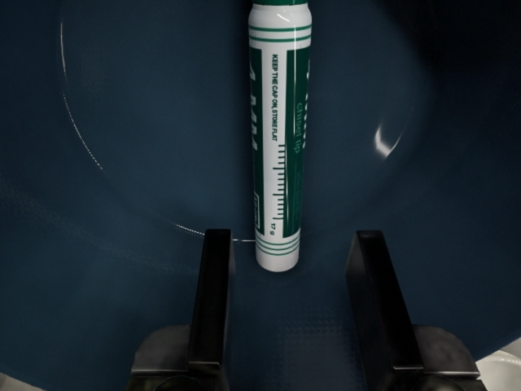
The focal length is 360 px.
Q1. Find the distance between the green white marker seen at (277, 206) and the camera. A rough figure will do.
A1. 5 in.

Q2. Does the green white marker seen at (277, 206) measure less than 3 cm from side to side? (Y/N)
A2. Y.

